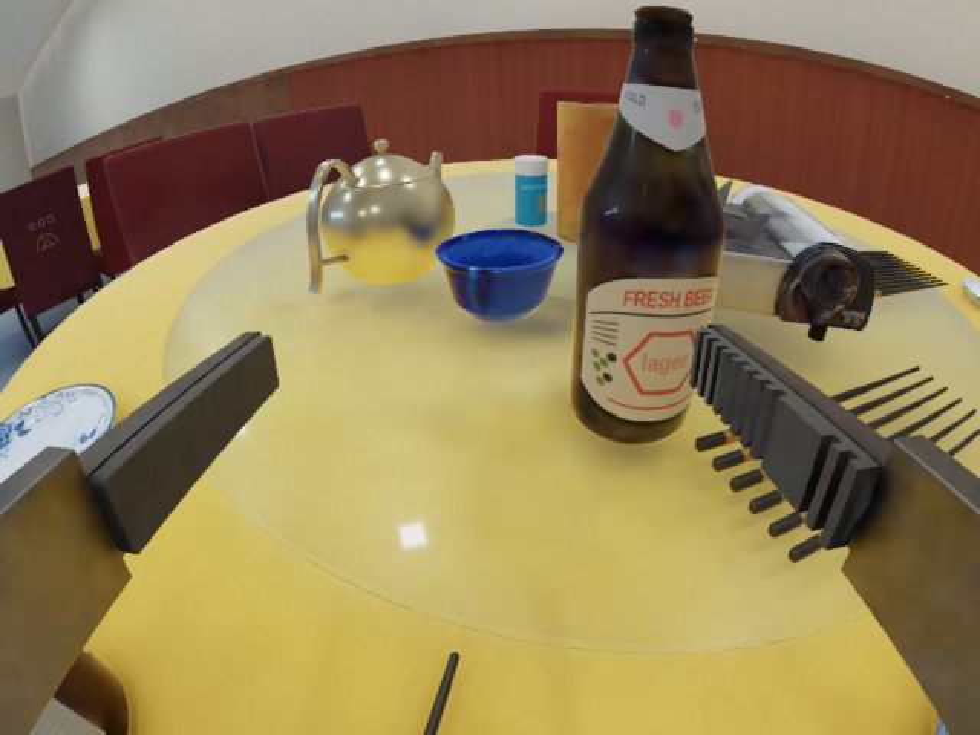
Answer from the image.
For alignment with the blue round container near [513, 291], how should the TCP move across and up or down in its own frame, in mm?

right: 20 / down: 47

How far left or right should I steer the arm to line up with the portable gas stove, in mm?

right: 223

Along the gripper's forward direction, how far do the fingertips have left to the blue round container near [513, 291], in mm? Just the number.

266

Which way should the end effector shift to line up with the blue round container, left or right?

right

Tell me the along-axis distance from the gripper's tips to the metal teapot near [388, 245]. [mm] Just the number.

332

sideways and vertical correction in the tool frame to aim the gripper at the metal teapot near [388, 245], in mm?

left: 85 / down: 20

